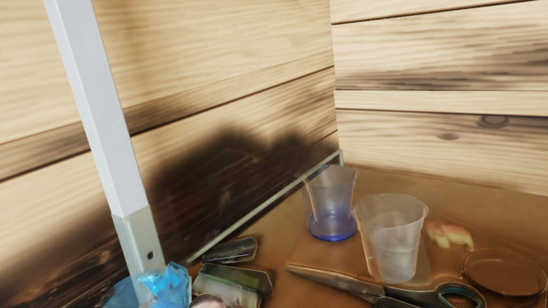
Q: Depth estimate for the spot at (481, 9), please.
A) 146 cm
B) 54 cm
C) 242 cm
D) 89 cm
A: B) 54 cm
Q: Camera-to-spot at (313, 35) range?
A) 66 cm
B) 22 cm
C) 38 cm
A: A) 66 cm
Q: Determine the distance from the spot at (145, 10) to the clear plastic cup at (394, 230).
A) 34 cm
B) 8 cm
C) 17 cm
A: A) 34 cm
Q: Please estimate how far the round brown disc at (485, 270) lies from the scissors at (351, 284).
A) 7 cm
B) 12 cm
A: B) 12 cm
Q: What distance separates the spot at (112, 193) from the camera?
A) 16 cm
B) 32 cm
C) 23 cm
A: B) 32 cm
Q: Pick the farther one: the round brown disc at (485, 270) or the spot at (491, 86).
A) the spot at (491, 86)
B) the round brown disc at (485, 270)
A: A) the spot at (491, 86)
